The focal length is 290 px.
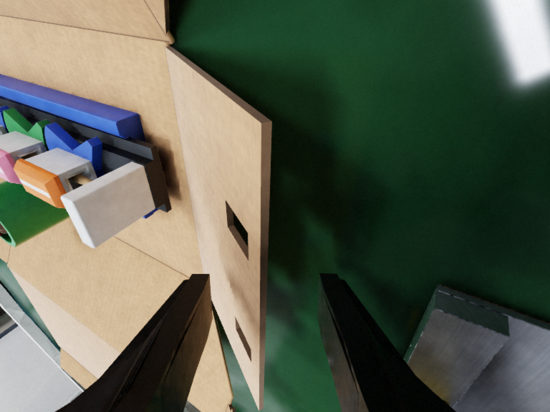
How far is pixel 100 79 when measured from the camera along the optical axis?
156mm

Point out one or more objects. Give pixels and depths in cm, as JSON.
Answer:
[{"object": "blue slab", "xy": [99, 111], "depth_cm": 15.5}]

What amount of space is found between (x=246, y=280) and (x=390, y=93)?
0.258 ft

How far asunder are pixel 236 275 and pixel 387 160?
0.235ft

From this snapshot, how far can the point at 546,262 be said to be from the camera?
0.314ft

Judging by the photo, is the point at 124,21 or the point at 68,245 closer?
the point at 124,21

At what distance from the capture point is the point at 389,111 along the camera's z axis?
9.6cm

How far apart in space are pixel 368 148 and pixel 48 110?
18.1 centimetres

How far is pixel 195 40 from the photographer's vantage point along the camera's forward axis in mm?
119

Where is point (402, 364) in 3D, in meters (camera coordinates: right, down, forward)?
(0.033, 0.041, 0.076)

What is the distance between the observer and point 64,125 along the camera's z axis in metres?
0.17

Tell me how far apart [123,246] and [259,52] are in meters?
0.21

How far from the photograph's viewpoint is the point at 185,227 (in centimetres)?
19.2

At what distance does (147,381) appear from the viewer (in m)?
0.07

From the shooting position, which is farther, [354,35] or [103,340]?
[103,340]

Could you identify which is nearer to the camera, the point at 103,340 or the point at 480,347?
the point at 480,347

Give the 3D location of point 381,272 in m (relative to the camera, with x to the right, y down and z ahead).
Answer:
(0.048, 0.030, 0.133)

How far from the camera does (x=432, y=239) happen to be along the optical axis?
4.40 inches
